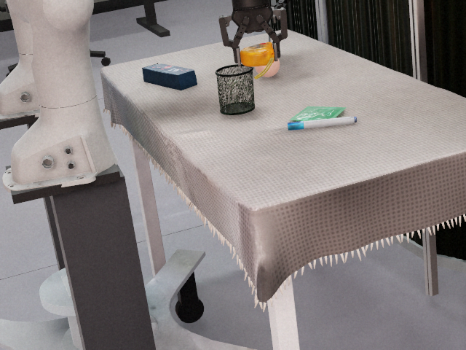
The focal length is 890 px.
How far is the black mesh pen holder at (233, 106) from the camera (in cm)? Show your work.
Real span ≈ 7.7 cm
Edges: (218, 90), (253, 88)
Span in the image = √((253 − 218)² + (90 − 88)²) = 35 px
Depth = focal length × real span ÷ span in the image = 890 × 7.7 ÷ 35 = 195.8 cm
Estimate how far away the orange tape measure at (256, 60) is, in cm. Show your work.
Real span ≈ 6.4 cm
Edges: (245, 66), (273, 52)
Span in the image = √((273 − 245)² + (66 − 52)²) = 31 px
Depth = focal length × real span ÷ span in the image = 890 × 6.4 ÷ 31 = 183.7 cm
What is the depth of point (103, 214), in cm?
172.3
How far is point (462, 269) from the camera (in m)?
2.396
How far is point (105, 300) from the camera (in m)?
1.783
